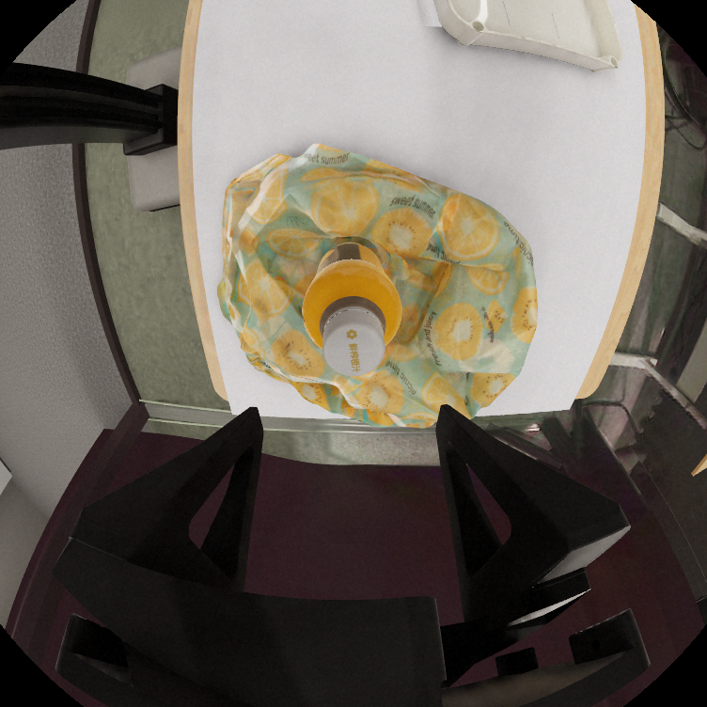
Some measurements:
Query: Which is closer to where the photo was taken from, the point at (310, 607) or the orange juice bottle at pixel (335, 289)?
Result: The point at (310, 607).
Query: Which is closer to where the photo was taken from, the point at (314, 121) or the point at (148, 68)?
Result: The point at (314, 121).
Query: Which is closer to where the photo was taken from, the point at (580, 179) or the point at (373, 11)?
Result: The point at (373, 11).
